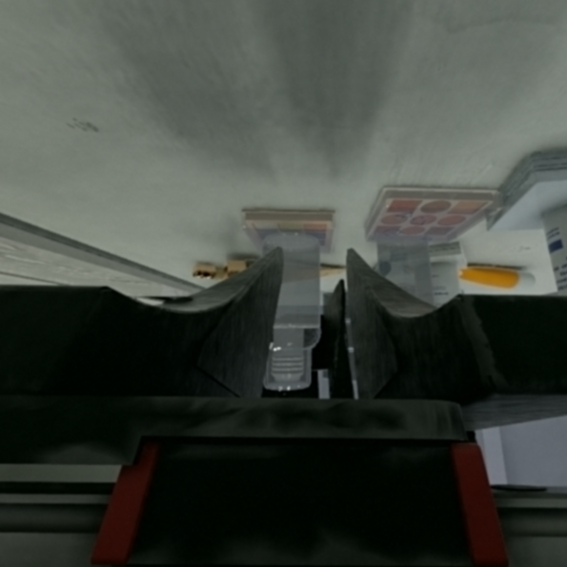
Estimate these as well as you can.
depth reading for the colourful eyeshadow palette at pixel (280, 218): 20.7 cm
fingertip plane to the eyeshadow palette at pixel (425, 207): 3.5 cm
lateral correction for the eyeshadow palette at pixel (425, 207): right
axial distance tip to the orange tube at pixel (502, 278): 9.8 cm
